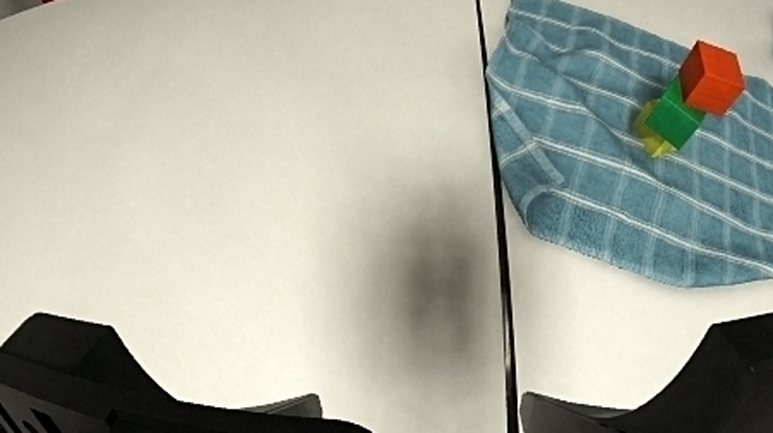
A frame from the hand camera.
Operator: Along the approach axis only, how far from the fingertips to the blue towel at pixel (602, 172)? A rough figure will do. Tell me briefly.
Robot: About 13 in along the axis.
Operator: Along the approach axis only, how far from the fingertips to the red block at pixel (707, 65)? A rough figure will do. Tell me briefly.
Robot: About 10 in along the axis.
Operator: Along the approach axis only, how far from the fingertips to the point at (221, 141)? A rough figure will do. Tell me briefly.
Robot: About 15 in along the axis.
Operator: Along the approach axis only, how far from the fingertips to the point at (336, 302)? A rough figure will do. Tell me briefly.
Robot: About 9 in along the axis.
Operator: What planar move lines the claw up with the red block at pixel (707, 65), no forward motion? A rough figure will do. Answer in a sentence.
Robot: 11 in right and 4 in up should do it.
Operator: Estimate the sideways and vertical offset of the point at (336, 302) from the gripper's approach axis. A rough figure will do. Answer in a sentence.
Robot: The alignment correction needed for the point at (336, 302) in the gripper's own frame is 3 in left and 5 in down.
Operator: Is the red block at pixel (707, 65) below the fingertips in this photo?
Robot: No.
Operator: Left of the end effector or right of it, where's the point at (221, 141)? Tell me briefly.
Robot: Looks like left.
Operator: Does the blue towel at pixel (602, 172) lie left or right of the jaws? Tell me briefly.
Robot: Right!
